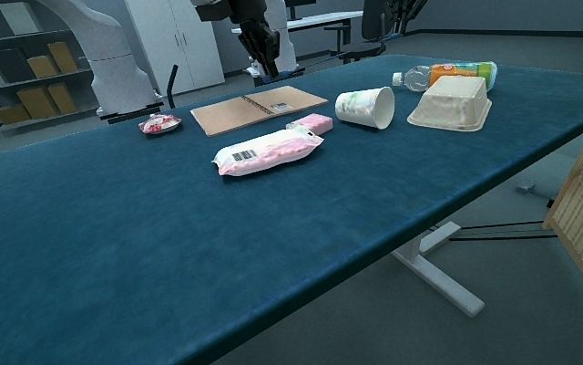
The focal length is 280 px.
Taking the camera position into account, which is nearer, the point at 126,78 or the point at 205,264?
the point at 205,264

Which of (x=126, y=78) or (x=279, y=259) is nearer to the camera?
(x=279, y=259)

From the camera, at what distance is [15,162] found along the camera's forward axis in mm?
579

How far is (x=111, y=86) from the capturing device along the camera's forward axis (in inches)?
29.81

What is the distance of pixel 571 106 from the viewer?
505 millimetres

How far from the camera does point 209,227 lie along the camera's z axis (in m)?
0.34

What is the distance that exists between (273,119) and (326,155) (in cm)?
21.3

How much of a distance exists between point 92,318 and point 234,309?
5.13 inches

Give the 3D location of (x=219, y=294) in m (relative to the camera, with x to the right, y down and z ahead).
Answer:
(-0.067, 0.103, 0.256)

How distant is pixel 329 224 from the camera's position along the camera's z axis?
1.043 feet

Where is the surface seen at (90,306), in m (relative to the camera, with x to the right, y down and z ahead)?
(-0.189, 0.116, 0.261)

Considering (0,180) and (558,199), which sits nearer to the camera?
(0,180)

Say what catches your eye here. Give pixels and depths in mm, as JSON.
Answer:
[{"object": "brown spiral notebook", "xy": [219, 123], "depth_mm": 624}, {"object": "small pink block", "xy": [314, 124], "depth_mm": 510}, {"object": "beige food container", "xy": [469, 97], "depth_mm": 463}, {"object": "white paper cup", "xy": [376, 109], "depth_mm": 545}]

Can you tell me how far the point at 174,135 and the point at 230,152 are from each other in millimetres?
241

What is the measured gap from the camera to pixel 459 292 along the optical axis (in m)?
0.96

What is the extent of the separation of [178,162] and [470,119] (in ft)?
1.67

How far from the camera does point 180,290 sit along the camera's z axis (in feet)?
0.87

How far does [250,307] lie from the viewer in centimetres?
24.1
